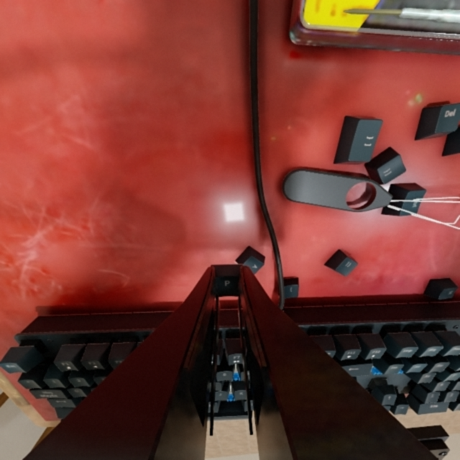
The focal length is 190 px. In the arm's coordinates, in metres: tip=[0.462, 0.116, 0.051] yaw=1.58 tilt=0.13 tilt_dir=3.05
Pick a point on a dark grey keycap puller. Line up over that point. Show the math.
Dark grey keycap puller: at (315, 191)
Where the gripper would land: (225, 237)
Gap right in the picture ≈ 0.061 m
Gap up in the picture ≈ 0.034 m
Picture right, in the arm's axes = (cos(yaw), sin(yaw)) = (cos(1.58), sin(1.58)) = (-0.009, 1.000)
Picture up, in the arm's axes = (-sin(yaw), cos(yaw)) = (-1.000, -0.009)
Move = gap right × picture right + gap up × picture up = 0.061 × (-0.009, 1.000) + 0.034 × (-1.000, -0.009) = (-0.035, 0.061) m
Target = tip + move = (0.462, 0.116) + (-0.035, 0.061) = (0.427, 0.177) m
Length of the move = √((-0.035)² + 0.061²) = 0.070 m
Lined up before the move (within 0.02 m)? 0.070 ≥ 0.02, so no
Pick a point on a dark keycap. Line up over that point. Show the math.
Dark keycap: at (409, 188)
Where the gripper would land: (225, 237)
Gap right in the picture ≈ 0.124 m
Gap up in the picture ≈ 0.035 m
Picture right, in the arm's axes = (cos(yaw), sin(yaw)) = (cos(1.58), sin(1.58)) = (-0.009, 1.000)
Picture up, in the arm's axes = (-sin(yaw), cos(yaw)) = (-1.000, -0.009)
Move = gap right × picture right + gap up × picture up = 0.124 × (-0.009, 1.000) + 0.035 × (-1.000, -0.009) = (-0.036, 0.124) m
Target = tip + move = (0.462, 0.116) + (-0.036, 0.124) = (0.426, 0.240) m
Length of the move = √((-0.036)² + 0.124²) = 0.129 m
Lined up before the move (within 0.02 m)? 0.129 ≥ 0.02, so no
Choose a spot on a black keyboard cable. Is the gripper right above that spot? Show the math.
Black keyboard cable: at (254, 80)
Where the gripper would land: (225, 237)
Gap right in the picture ≈ 0.019 m
Gap up in the picture ≈ 0.096 m
Picture right, in the arm's axes = (cos(yaw), sin(yaw)) = (cos(1.58), sin(1.58)) = (-0.009, 1.000)
Picture up, in the arm's axes = (-sin(yaw), cos(yaw)) = (-1.000, -0.009)
Move = gap right × picture right + gap up × picture up = 0.019 × (-0.009, 1.000) + 0.096 × (-1.000, -0.009) = (-0.096, 0.018) m
Target = tip + move = (0.462, 0.116) + (-0.096, 0.018) = (0.366, 0.134) m
Length of the move = √((-0.096)² + 0.018²) = 0.098 m
Lined up (within 0.02 m)? 0.098 ≥ 0.02, so no
